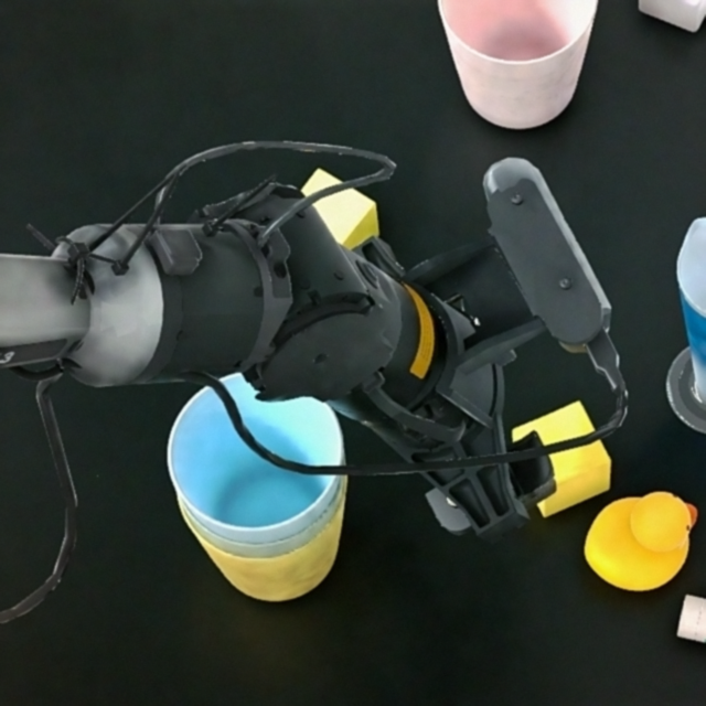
Seen from the camera, the yellow rubber duck located at 654,551 lies at a depth of 1.29 metres.
Measured point to point, the yellow rubber duck located at 654,551 and the green cup located at 249,551 are 0.19 metres apart.
Relative to the camera, the yellow cup located at 253,576 sits at a depth of 1.26 metres.
The estimated depth of the green cup located at 249,551 from the camera is 1.22 metres.
The camera sees the spot at 227,571 at a depth of 1.27 metres.
Of the two, the spot at 494,127 and the spot at 351,352, the farther is the spot at 494,127.
The camera is separated from the spot at 88,145 by 1.42 metres.
